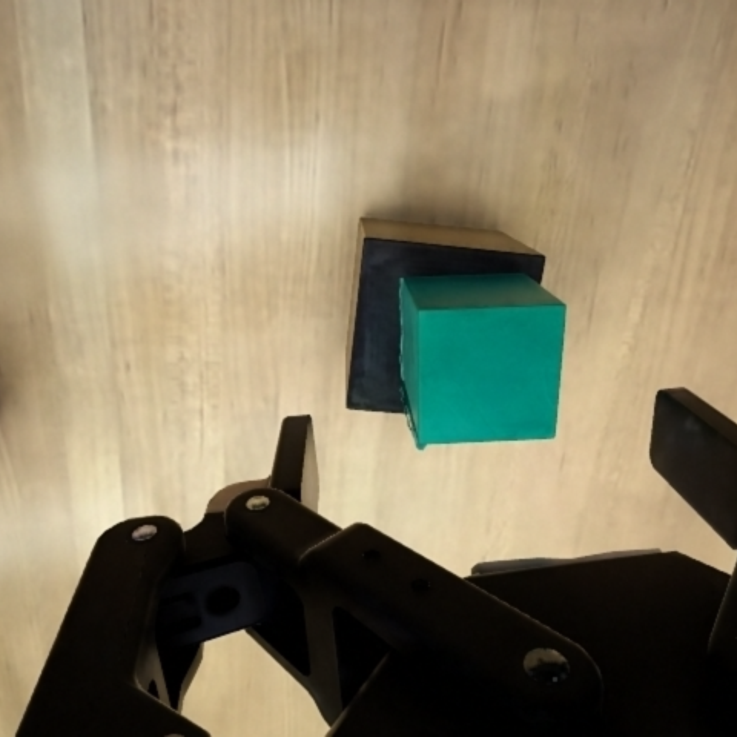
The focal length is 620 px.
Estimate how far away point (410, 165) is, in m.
0.273
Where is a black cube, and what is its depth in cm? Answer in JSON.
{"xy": [378, 275], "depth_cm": 22.1}
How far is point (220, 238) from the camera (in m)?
0.280
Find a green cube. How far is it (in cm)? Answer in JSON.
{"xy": [502, 383], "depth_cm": 18.8}
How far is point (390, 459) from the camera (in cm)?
32.3
